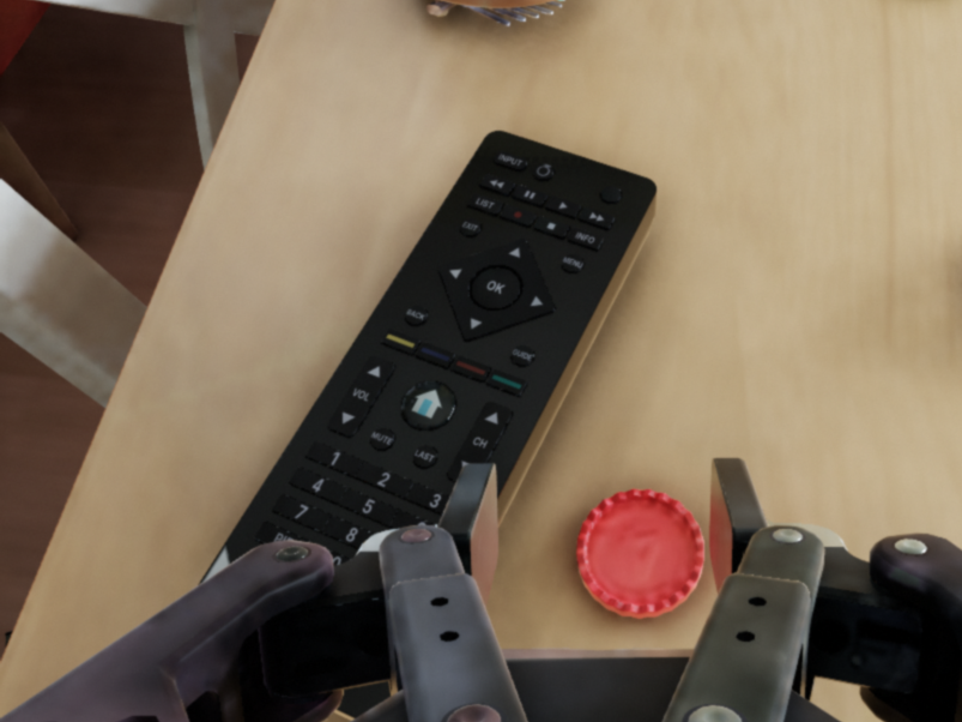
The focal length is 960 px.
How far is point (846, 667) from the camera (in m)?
0.150
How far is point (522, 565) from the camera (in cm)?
24.7
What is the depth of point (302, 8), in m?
0.344
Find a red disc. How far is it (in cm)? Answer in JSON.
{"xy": [636, 529], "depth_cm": 24.5}
